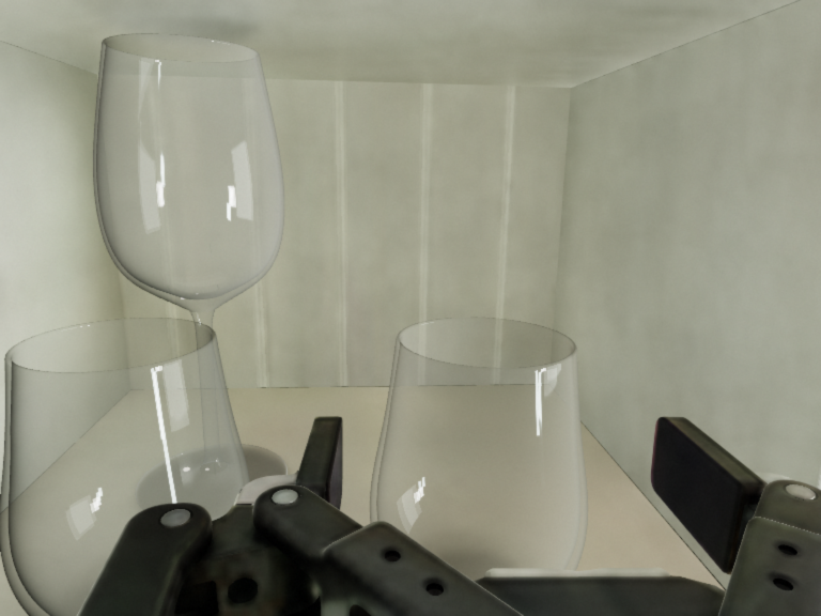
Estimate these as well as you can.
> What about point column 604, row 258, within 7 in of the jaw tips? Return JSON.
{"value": false}
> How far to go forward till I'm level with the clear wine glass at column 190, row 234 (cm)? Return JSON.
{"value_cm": 10.8}
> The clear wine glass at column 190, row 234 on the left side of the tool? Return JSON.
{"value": true}
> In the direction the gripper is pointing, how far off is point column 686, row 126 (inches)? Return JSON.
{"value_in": 5.2}
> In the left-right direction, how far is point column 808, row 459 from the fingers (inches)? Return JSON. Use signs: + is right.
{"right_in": 4.7}
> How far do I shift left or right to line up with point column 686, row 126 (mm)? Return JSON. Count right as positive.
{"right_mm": 119}
